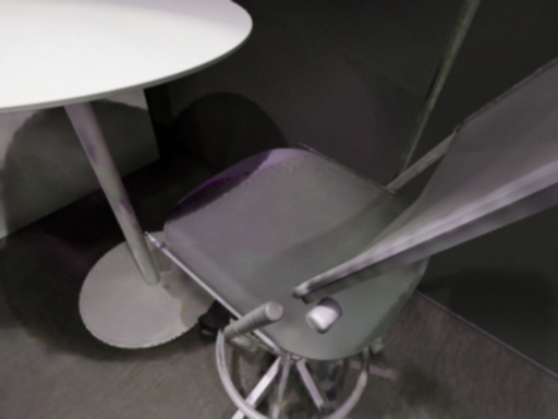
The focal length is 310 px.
closest between point column 358, row 150 and the chair at pixel column 269, row 256: The chair at pixel column 269, row 256.
point-to-point distance the chair at pixel column 269, row 256–point column 271, row 405: 776 mm.
point column 379, row 126 camera range: 1111 mm.
